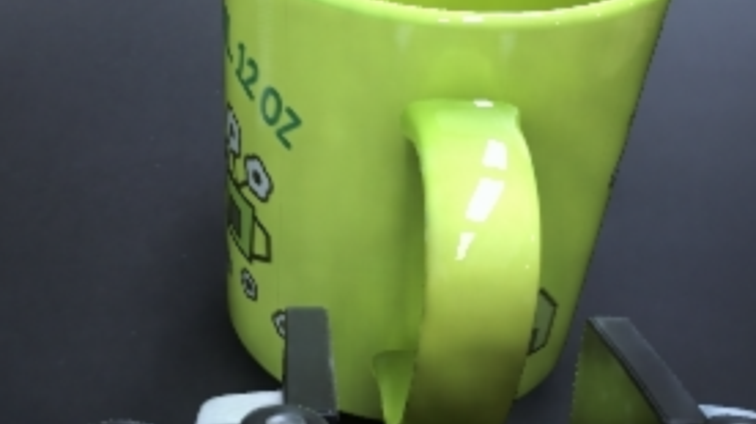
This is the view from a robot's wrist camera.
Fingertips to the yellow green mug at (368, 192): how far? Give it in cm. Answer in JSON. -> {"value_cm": 3.4}
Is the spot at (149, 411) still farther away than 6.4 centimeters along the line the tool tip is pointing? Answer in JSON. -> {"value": false}
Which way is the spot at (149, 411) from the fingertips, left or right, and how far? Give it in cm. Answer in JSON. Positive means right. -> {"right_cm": -5.7}
